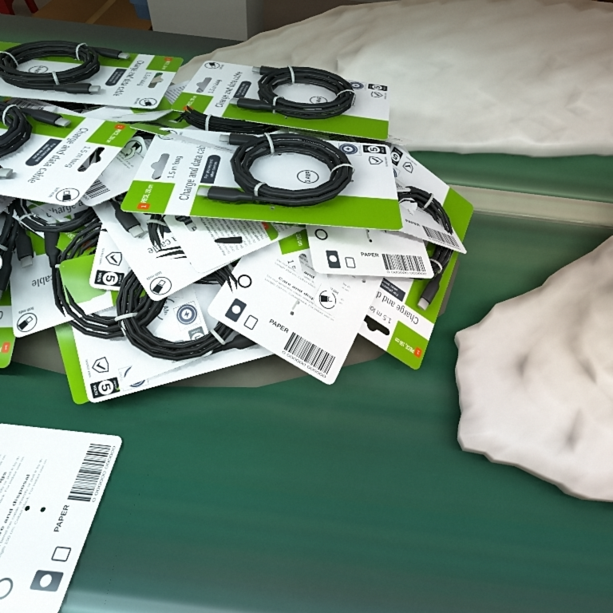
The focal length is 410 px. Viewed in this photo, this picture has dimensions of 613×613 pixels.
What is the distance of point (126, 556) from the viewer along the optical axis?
23.9 centimetres

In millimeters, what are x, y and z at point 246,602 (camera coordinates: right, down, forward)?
(-34, 165, 229)

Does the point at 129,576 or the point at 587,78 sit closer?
the point at 129,576

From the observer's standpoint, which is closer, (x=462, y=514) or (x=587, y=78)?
(x=462, y=514)

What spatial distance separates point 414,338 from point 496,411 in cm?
7.6

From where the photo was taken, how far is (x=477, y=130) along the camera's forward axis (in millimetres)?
541

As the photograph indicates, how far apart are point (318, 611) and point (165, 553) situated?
0.308 ft

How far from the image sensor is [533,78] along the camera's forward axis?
56.5cm

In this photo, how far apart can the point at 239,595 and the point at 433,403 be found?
182 mm

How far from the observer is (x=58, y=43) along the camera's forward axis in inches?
14.67

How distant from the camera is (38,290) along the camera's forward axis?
287 mm

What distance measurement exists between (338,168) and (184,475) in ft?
0.758

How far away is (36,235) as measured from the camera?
0.989 ft

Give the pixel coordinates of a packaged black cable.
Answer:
[187,183]

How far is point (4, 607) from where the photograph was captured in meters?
0.219

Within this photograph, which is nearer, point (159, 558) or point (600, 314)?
point (159, 558)

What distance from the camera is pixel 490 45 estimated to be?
58.8cm

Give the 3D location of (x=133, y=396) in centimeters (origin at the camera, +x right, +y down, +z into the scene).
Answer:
(-12.7, 6.6, 30.1)
